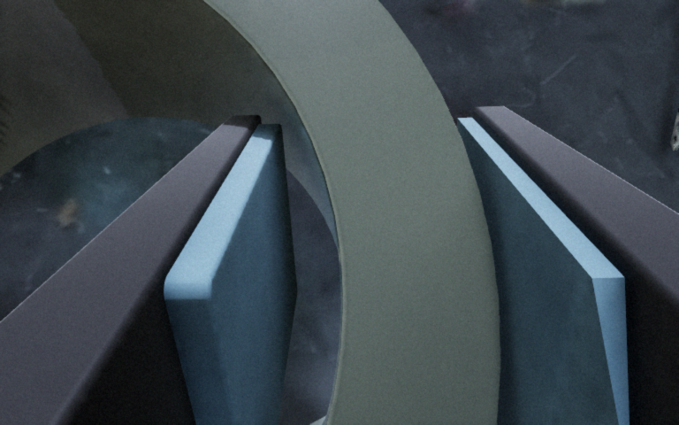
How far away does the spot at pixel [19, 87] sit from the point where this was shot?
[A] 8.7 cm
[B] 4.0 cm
A
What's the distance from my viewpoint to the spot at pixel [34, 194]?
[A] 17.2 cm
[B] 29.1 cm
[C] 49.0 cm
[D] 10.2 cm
A
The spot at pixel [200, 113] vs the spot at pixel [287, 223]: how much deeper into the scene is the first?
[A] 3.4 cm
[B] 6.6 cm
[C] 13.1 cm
A
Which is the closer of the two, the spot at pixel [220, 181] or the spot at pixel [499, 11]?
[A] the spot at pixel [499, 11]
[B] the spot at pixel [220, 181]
B
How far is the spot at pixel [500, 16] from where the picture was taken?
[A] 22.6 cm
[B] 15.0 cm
A
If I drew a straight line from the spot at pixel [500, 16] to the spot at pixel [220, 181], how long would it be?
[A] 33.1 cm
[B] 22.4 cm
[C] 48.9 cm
B
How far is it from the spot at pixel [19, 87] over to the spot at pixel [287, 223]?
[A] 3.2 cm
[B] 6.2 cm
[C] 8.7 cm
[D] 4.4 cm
B
